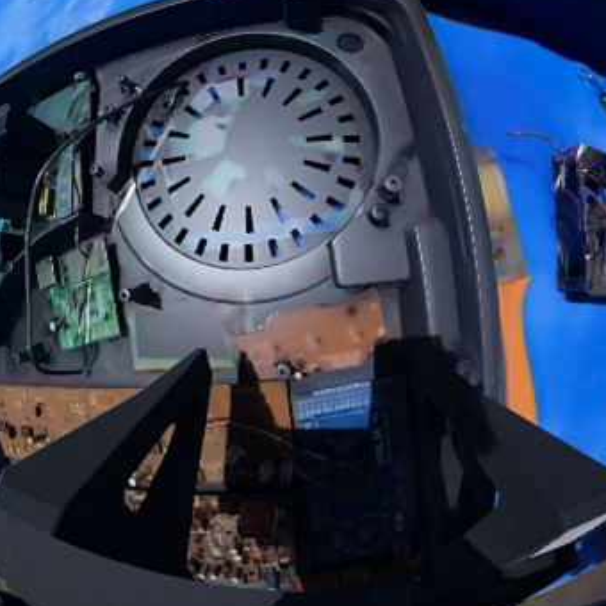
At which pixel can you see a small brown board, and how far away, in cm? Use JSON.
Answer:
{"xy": [341, 330], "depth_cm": 13.8}

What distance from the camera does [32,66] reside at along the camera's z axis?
104 mm

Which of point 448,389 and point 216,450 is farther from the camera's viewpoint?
point 216,450

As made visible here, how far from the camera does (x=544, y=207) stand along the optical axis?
146 mm

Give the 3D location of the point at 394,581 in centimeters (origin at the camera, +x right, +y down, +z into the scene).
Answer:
(5.3, 16.6, 14.7)

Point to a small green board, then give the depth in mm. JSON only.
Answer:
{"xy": [68, 282], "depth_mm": 138}

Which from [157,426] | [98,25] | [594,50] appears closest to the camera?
[157,426]

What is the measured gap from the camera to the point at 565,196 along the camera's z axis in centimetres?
13.6

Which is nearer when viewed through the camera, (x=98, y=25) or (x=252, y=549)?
(x=98, y=25)

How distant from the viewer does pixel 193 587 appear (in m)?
0.031

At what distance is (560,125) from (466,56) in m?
0.072

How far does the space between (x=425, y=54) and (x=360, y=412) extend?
5.90 inches

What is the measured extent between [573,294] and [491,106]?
116 mm

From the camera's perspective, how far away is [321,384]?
142 millimetres

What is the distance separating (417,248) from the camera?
4.71 inches

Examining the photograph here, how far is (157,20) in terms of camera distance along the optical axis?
0.351 ft

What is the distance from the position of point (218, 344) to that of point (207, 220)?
2.14 inches

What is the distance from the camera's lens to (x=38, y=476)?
1.61 inches

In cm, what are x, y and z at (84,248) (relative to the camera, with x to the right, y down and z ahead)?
(-10.2, -2.4, 13.3)

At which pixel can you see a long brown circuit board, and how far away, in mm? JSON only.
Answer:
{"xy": [241, 446], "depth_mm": 139}
